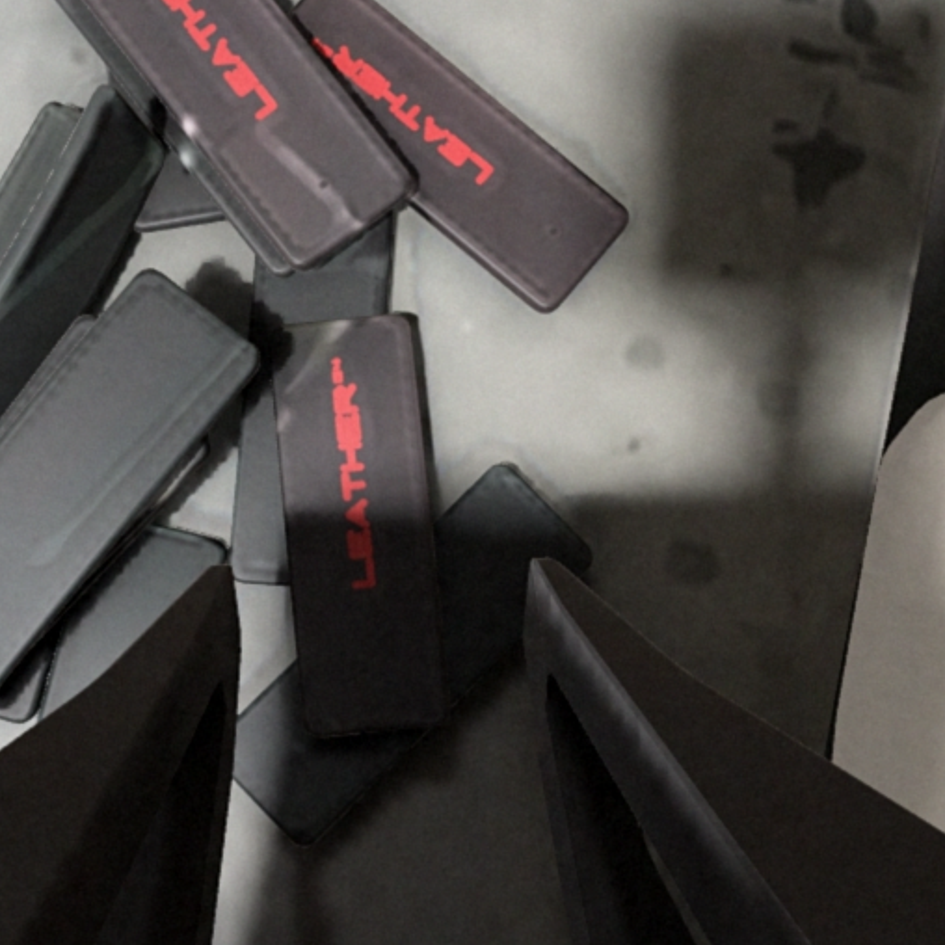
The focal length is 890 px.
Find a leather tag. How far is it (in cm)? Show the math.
Position in the image: (389, 570)
Edge pixels: (337, 320), (378, 730)
Size in the image = √((378 − 337)² + (730 − 320)²) = 412 px
Real size ≈ 6.4 cm
Depth = focal length × real size ÷ size in the image = 890 × 6.4 ÷ 412 = 13.8 cm
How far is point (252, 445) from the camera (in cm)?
14.1
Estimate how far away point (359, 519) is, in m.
0.138
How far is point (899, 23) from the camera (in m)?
0.150
